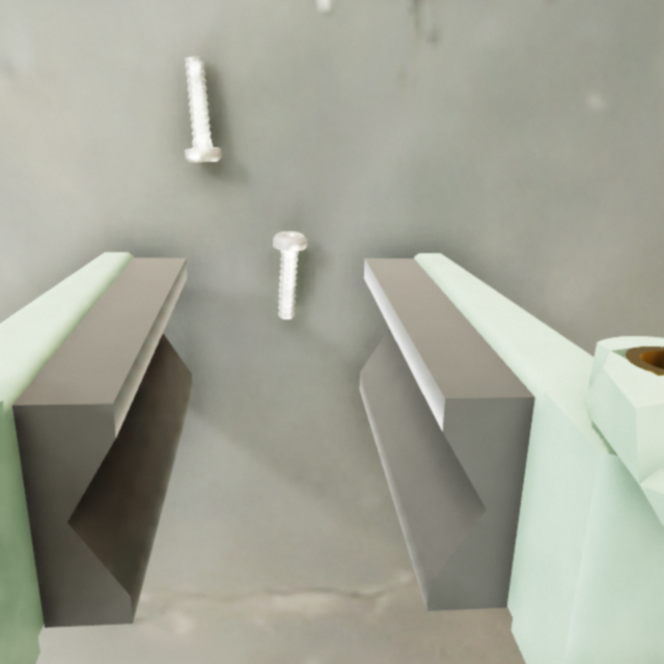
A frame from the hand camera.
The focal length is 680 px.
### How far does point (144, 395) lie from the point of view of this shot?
8 cm.

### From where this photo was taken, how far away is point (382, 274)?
9 cm.

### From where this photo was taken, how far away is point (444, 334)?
7 cm.

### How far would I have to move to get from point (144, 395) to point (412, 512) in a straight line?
4 cm.

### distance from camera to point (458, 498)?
6 cm.

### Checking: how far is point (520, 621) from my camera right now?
6 cm.

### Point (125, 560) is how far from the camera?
6 cm.

